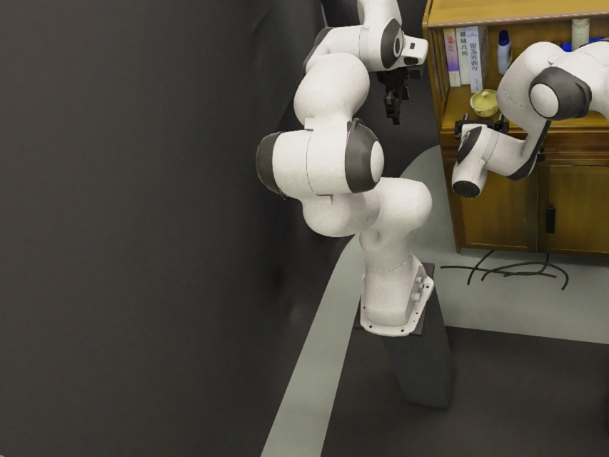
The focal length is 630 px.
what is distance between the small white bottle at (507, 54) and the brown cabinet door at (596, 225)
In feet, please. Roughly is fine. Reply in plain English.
roughly 2 ft
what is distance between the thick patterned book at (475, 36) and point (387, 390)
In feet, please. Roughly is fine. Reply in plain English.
roughly 4 ft
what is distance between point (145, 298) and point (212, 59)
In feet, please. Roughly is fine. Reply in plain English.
roughly 2 ft
